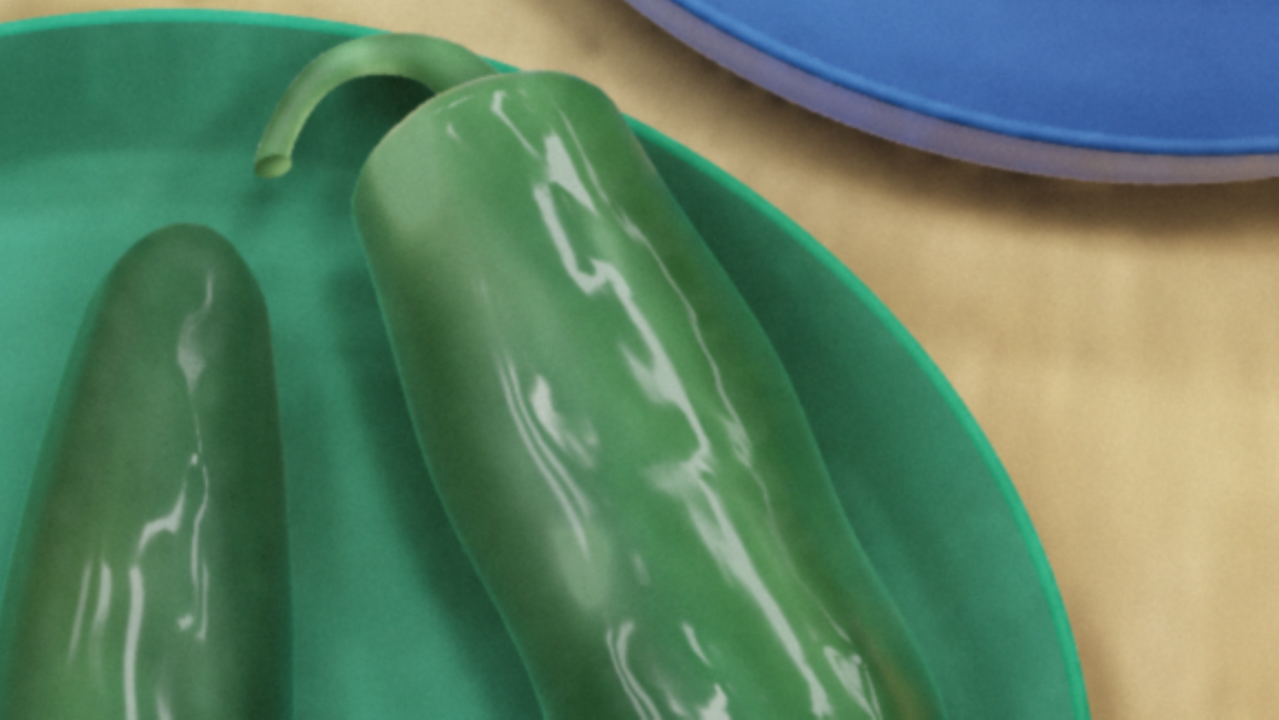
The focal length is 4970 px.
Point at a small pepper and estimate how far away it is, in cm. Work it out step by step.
Pixel: (160, 612)
Edges: (31, 471), (284, 471)
Size in the image = 284 - 31 = 253 px
Real size ≈ 2.7 cm
Depth = focal length · real size / size in the image = 4970 · 2.7 / 253 = 53.0 cm
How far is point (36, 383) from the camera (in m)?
0.55
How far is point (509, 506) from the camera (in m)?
0.52
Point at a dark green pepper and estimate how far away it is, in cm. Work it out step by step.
Pixel: (513, 303)
Edges: (437, 491), (757, 321)
Size in the image = √((757 - 437)² + (491 - 321)²) = 362 px
Real size ≈ 3.9 cm
Depth = focal length · real size / size in the image = 4970 · 3.9 / 362 = 53.5 cm
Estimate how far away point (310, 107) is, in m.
0.55
